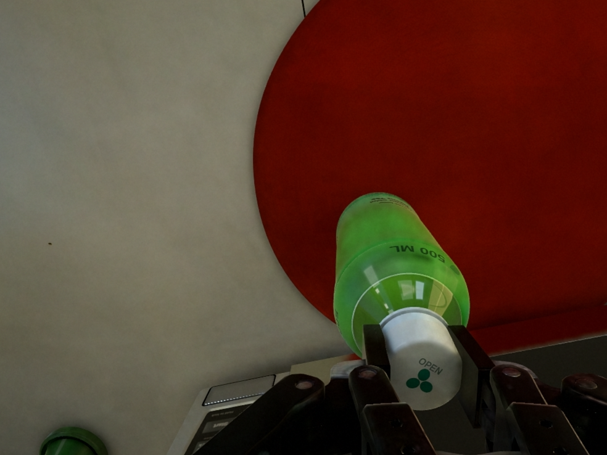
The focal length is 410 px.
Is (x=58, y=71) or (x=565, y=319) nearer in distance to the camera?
(x=565, y=319)

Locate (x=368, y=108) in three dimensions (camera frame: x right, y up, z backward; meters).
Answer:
(0.056, 0.100, -0.348)

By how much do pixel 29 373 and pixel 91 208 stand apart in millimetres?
198

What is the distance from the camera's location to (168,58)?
1.174 ft

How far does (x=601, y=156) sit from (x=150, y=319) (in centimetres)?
44.1

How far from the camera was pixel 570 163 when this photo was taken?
1.125 ft

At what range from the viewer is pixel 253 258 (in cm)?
39.4

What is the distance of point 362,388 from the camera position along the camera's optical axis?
11.1 centimetres

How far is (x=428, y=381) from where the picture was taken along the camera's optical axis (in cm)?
14.2

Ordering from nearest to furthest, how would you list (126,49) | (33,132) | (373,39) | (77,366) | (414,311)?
(414,311) → (373,39) → (126,49) → (33,132) → (77,366)

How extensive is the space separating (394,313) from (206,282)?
0.277 meters

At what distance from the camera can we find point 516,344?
325mm

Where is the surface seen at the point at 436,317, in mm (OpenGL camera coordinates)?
(53, -35, -158)

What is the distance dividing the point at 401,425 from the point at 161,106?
0.346 meters

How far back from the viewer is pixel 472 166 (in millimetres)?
351

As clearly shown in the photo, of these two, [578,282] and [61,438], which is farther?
[61,438]

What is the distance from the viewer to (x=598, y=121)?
0.333m
